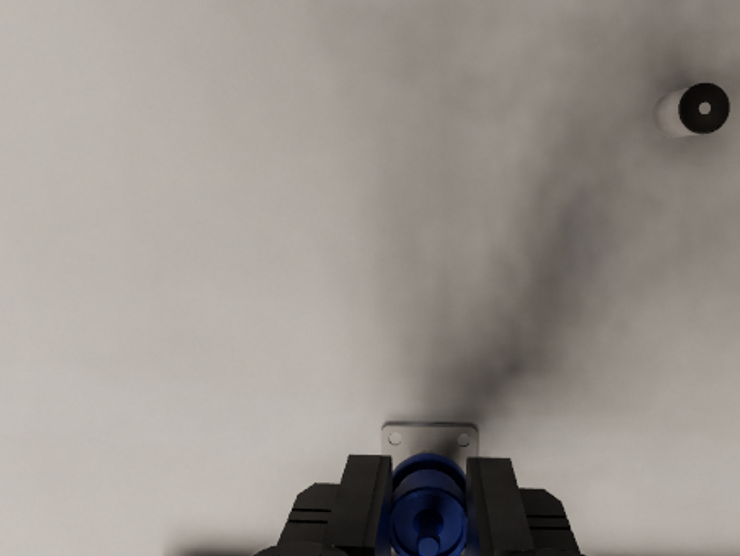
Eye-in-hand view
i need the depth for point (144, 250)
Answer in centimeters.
Roughly 17.5 cm.
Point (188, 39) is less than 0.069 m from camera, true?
no
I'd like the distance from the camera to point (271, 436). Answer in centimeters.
I'd say 17.7 cm.
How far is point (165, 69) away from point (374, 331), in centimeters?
It comes to 5.9 cm.
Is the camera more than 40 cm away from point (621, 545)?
no
